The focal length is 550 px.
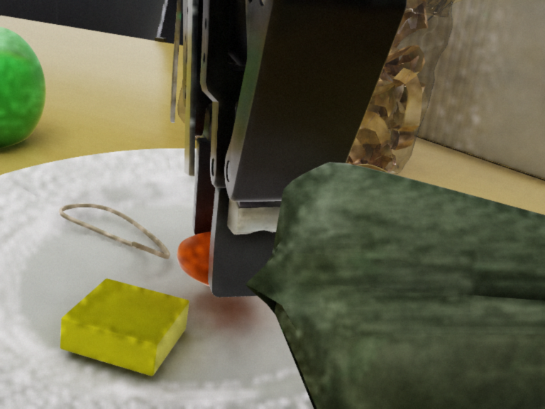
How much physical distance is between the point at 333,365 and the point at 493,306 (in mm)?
22

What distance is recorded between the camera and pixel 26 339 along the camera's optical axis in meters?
0.173

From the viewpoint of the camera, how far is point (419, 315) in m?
0.070

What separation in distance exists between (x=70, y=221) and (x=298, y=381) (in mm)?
135

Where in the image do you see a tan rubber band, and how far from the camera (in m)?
(72, 219), 0.245 m

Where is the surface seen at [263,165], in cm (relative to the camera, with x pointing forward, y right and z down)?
(12.9, -0.2, -0.9)

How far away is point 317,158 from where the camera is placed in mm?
131

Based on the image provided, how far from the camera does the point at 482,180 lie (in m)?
0.392

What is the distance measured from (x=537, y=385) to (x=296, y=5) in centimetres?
7.4

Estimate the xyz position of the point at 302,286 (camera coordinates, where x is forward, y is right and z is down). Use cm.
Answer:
(7.6, 0.4, 1.1)

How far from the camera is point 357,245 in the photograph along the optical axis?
0.251 feet

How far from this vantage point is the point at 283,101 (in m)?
0.116

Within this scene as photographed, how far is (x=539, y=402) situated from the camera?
0.215 feet

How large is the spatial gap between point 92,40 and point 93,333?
0.730m

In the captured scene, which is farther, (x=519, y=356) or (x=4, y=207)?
(x=4, y=207)

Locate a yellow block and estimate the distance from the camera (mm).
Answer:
[139, 329], 164 mm

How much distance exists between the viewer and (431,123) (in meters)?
0.467

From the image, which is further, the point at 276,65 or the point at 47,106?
the point at 47,106

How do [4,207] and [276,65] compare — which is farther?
[4,207]
